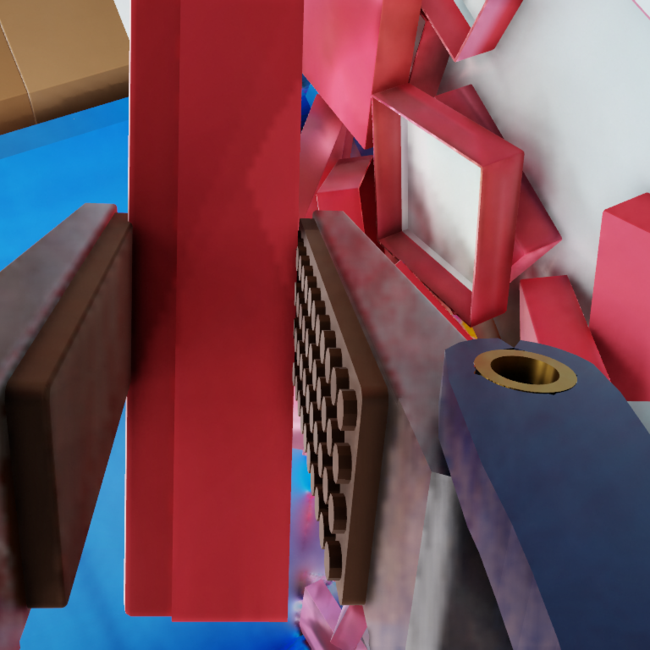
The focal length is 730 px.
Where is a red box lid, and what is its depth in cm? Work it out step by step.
Position in the image: (448, 156)
Endpoints: (447, 105), (455, 312)
Size in the image = √((455 - 447)² + (312 - 105)²) = 207 px
Actual size ≈ 10.1 cm
Depth = focal length · actual size / size in the image = 730 · 10.1 / 207 = 35.6 cm
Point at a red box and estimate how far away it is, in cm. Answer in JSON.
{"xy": [234, 138], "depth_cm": 9.3}
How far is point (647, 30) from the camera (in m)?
0.254
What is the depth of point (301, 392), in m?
0.086
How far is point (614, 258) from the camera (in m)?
0.278
